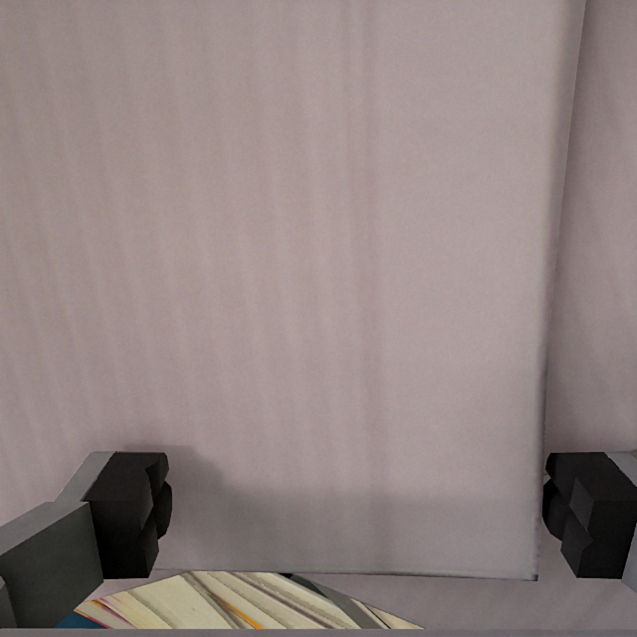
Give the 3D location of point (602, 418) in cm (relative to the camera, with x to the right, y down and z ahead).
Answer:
(5.8, 2.0, 10.2)

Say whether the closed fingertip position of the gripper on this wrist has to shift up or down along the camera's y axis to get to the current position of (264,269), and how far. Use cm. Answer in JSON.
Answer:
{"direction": "up", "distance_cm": 4.3}

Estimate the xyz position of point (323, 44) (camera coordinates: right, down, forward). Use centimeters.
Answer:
(0.1, -4.4, 7.9)

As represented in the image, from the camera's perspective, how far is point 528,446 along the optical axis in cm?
9.9

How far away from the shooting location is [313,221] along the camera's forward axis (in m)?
0.089

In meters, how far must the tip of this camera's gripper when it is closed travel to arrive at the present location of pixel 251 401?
0.028

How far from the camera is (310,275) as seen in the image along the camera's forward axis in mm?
92

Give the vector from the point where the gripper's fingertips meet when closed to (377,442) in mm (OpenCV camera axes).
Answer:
(4, -8, -5)

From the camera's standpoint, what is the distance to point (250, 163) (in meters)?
0.087

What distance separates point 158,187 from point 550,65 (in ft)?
0.222

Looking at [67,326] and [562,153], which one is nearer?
[562,153]

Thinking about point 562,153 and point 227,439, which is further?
point 227,439

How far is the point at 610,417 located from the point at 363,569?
6.3 cm

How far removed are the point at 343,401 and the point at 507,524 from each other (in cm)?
4.4

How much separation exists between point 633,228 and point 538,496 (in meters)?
0.055

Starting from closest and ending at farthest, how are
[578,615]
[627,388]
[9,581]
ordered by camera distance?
[9,581], [627,388], [578,615]

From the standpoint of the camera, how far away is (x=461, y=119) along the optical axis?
8.0 centimetres

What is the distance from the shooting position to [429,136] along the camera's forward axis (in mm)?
82

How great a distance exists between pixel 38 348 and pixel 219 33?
0.234 feet

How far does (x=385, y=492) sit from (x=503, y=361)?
0.038 meters

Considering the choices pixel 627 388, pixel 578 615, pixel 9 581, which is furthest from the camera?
pixel 578 615

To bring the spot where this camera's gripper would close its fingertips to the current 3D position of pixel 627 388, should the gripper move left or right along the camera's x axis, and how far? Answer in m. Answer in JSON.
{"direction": "right", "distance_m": 0.053}

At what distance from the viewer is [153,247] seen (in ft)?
0.308

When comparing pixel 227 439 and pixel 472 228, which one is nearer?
pixel 472 228

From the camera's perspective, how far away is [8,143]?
0.297 feet

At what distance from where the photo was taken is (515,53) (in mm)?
76

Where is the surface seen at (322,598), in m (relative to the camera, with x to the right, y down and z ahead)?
(0.002, 0.157, 0.279)
